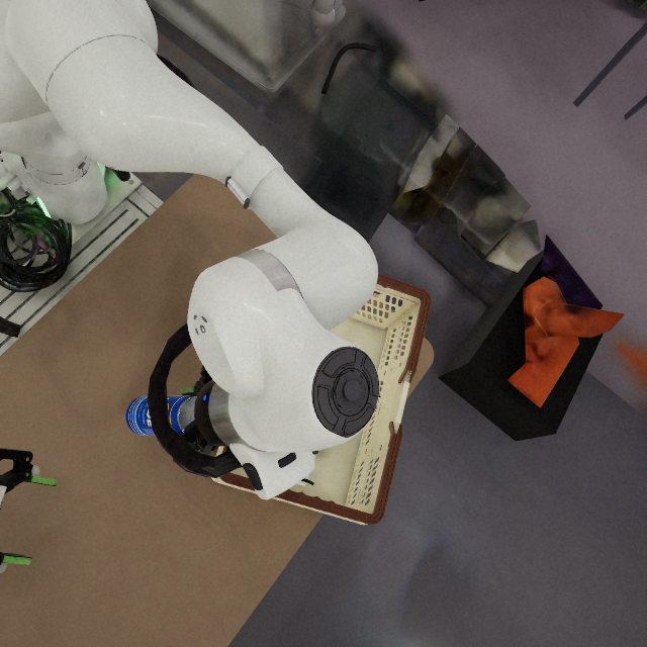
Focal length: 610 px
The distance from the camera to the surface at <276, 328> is 47 cm.
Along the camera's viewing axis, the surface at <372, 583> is 193 cm out.
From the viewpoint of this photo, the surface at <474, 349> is 201 cm away.
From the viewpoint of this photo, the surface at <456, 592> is 198 cm away.
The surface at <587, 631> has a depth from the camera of 205 cm.
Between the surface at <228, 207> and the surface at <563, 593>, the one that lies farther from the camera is the surface at <563, 593>.
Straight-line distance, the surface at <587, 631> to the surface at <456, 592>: 49 cm.
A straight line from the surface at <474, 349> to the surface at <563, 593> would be 89 cm long.
